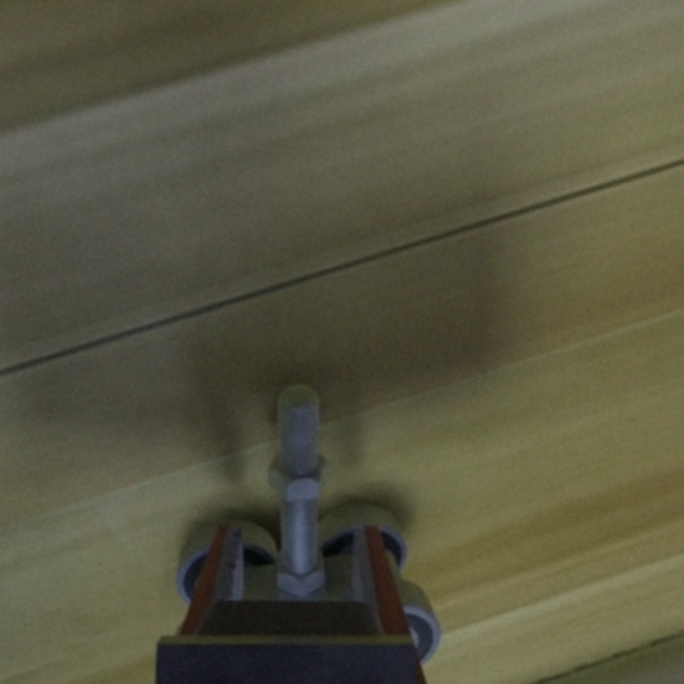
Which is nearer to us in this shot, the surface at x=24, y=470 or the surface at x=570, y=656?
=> surface at x=24, y=470
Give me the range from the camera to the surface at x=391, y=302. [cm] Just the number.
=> 16.1
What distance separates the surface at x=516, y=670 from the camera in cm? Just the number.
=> 26.1
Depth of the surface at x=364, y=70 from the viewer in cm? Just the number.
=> 13.0
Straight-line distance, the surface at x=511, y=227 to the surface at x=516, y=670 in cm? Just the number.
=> 21.5
